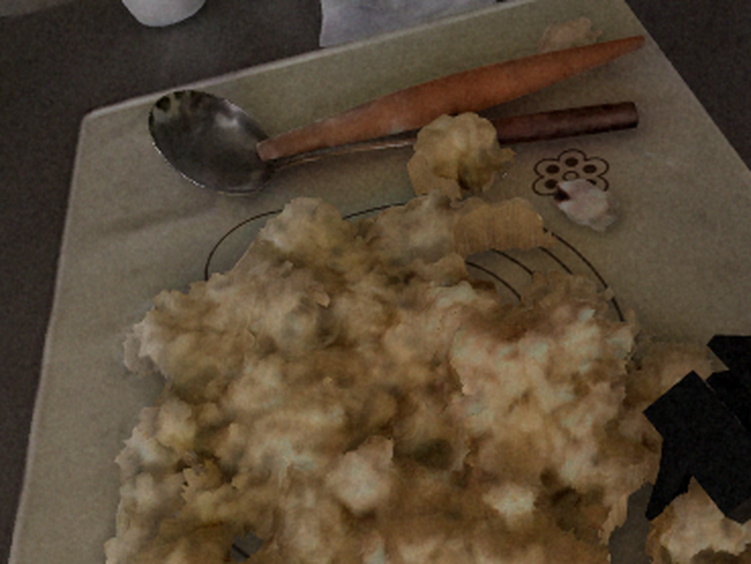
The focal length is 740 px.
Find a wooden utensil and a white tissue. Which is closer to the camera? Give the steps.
Wooden utensil: pixel (369, 119), depth: about 57.4 cm
White tissue: pixel (403, 5), depth: about 70.2 cm
Depths: 57.4 < 70.2
Closer to the camera: wooden utensil
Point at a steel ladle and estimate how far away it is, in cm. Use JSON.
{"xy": [202, 139], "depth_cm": 58.7}
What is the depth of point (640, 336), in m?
0.44
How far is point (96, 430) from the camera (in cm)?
46.2
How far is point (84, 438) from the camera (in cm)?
45.9
